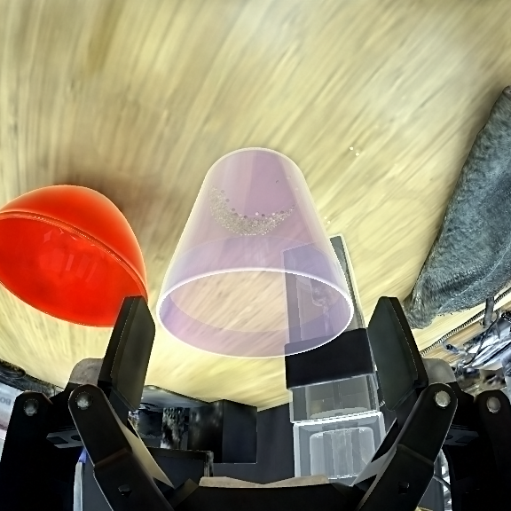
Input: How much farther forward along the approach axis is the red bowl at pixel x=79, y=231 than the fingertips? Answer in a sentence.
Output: Measured along the approach axis, the fingertips are short of the red bowl at pixel x=79, y=231 by 1.0 cm.
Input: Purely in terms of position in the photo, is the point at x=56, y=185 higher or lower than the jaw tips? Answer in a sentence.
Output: The point at x=56, y=185 is higher in the photo.
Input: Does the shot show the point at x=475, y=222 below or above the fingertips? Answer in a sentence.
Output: In the shot, the point at x=475, y=222 is above the fingertips.
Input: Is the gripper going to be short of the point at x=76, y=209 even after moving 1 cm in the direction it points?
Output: yes
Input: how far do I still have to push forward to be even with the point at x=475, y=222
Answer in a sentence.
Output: Counting only the direction the gripper points, the point at x=475, y=222 is ahead of the jaw tips by 5.4 cm.
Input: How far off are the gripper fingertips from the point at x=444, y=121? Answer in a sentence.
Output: The distance separating the point at x=444, y=121 from the fingertips is 12.7 cm.
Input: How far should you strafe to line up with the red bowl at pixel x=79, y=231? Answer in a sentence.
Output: The sideways correction needed to align the end effector with the red bowl at pixel x=79, y=231 is 7.7 cm to the left.
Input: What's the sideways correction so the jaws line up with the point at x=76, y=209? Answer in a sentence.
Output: The lateral offset of the point at x=76, y=209 from the gripper fingertips is 8.4 cm to the left.
